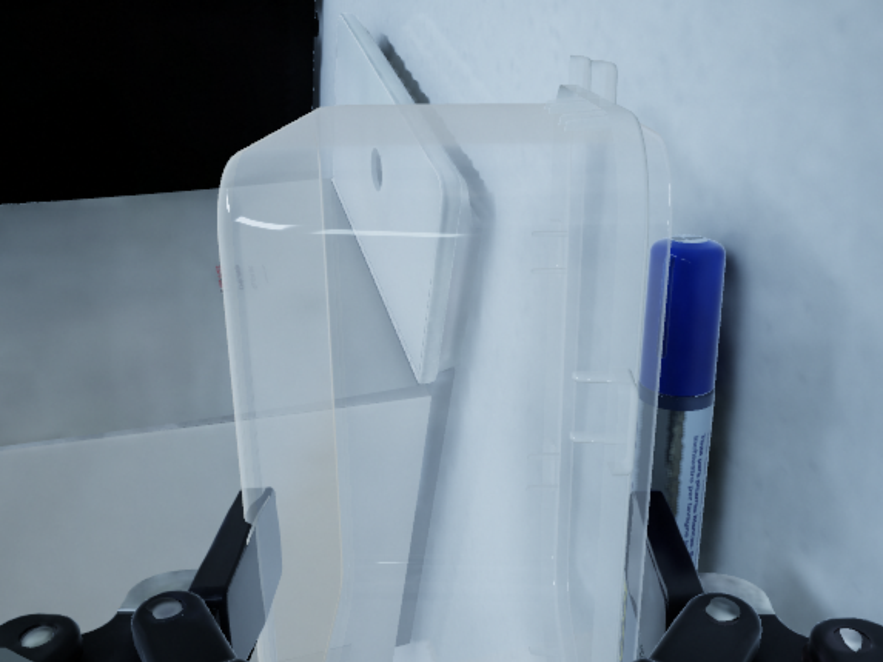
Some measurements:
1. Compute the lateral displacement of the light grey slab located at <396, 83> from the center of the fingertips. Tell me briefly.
Just about 2.8 cm left.
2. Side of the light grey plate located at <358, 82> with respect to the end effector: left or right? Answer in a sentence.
That's left.
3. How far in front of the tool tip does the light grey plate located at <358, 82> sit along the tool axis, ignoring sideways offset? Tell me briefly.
26.2 cm.
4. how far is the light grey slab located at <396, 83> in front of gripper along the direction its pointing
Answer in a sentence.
The light grey slab located at <396, 83> is 22.0 cm ahead.
